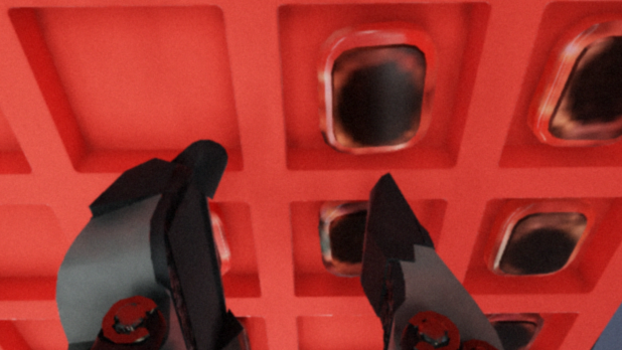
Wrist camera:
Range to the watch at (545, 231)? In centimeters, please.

17.1 centimeters

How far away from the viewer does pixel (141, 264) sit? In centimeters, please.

8.3 centimeters

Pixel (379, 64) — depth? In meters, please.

0.126 meters

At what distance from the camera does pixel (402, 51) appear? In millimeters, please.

124 millimeters

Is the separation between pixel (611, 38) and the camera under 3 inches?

No

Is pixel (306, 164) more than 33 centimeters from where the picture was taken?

No

